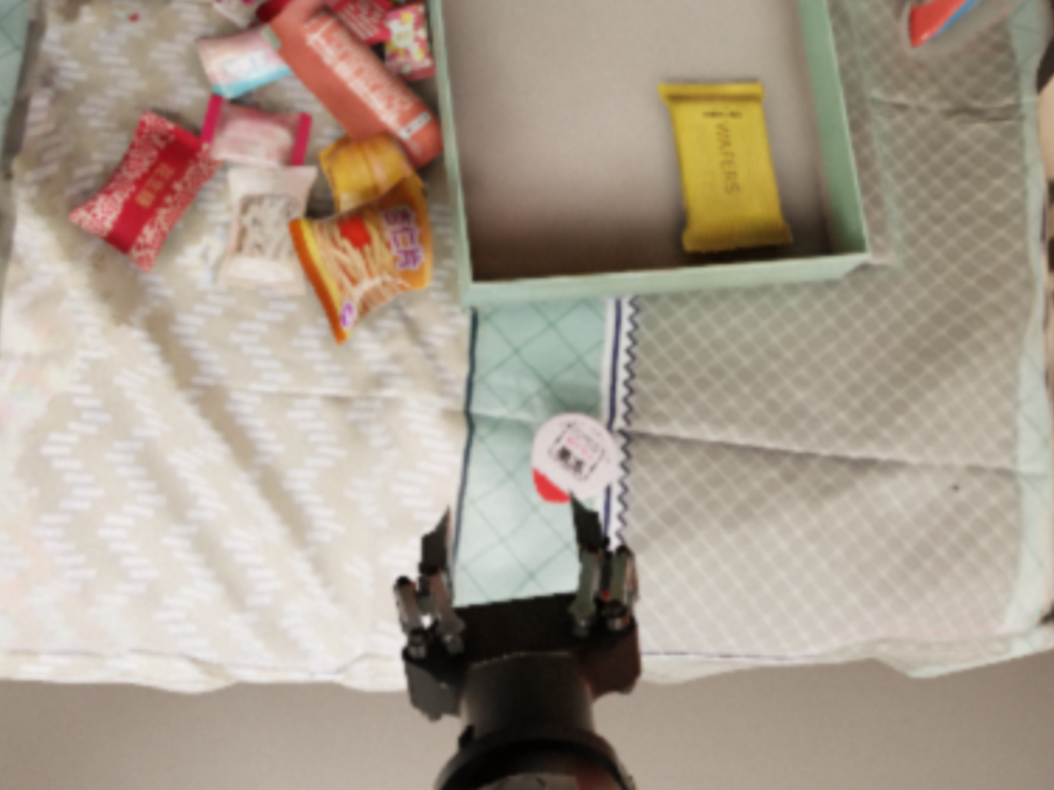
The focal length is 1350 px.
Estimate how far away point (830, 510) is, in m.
0.749
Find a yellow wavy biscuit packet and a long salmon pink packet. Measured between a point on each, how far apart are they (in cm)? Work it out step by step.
Yellow wavy biscuit packet: pixel (726, 170), depth ≈ 78.0 cm
Long salmon pink packet: pixel (400, 111), depth ≈ 76.4 cm
Gap across the image ≈ 18.9 cm
Depth gap = 78.0 − 76.4 = 1.6 cm
Straight-line distance = √(gap across the image² + depth gap²) = √(18.9² + 1.6²) = 19.0 cm
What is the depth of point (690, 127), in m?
0.782
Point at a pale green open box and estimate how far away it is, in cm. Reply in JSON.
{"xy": [527, 144], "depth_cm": 78.1}
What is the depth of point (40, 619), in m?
0.690
